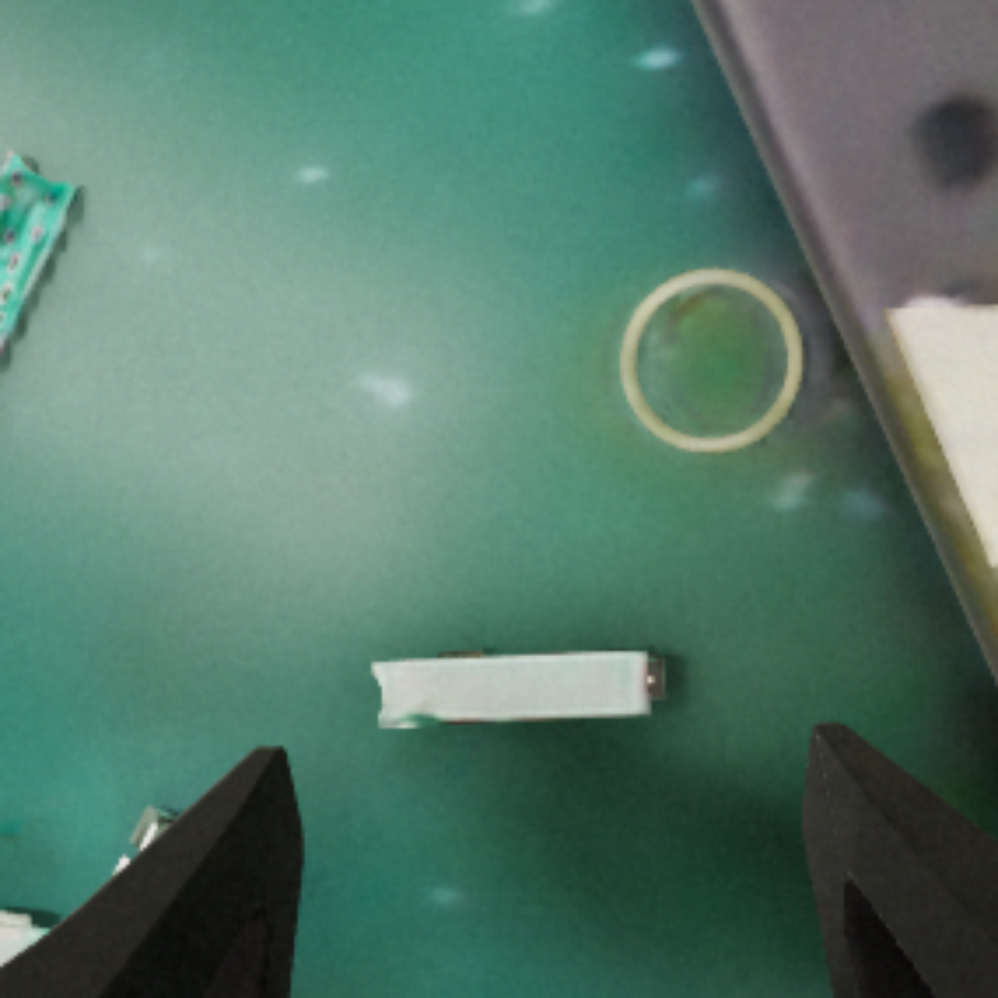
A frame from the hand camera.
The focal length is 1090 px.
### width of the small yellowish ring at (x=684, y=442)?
Roughly 0.9 in.

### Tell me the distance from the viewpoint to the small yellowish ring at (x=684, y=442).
Roughly 5.3 in.

